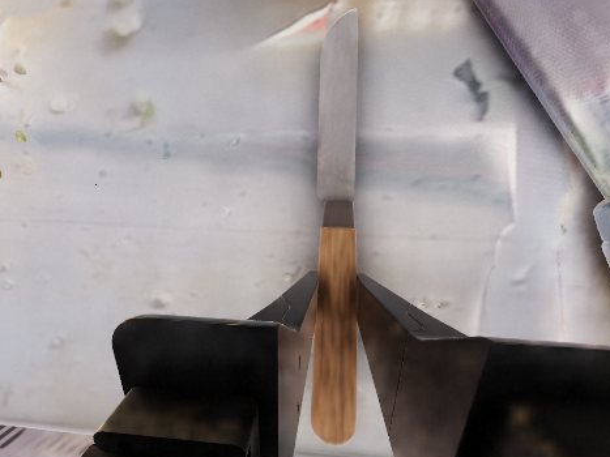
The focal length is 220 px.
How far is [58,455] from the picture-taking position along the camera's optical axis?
28.7cm

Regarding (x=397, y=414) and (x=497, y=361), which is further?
(x=397, y=414)

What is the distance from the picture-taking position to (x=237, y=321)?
0.036 metres

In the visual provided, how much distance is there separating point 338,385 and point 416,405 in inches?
2.07

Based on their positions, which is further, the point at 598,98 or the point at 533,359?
the point at 598,98

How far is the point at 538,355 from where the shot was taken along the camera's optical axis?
0.111 feet

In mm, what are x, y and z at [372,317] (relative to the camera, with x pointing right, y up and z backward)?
(24, -31, -79)

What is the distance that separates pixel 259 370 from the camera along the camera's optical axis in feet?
0.124

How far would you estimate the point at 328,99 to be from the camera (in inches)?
4.12

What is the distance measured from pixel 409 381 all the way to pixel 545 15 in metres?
0.170

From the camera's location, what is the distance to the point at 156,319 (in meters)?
0.036

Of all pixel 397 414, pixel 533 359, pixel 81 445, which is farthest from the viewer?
pixel 81 445

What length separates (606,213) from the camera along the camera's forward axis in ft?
0.335

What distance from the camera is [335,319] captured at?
0.097 meters

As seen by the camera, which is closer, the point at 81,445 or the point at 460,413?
the point at 460,413

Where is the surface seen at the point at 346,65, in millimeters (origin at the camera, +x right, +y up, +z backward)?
(19, 77, -104)

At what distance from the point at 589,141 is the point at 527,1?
72 mm

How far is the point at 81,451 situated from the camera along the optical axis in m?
0.292

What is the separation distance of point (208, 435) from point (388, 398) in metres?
0.055

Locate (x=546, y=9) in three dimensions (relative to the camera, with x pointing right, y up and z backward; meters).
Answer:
(0.113, 0.103, -0.104)

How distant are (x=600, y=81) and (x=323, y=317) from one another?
0.548ft

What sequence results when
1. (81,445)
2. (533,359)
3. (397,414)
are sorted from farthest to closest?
(81,445) > (397,414) > (533,359)
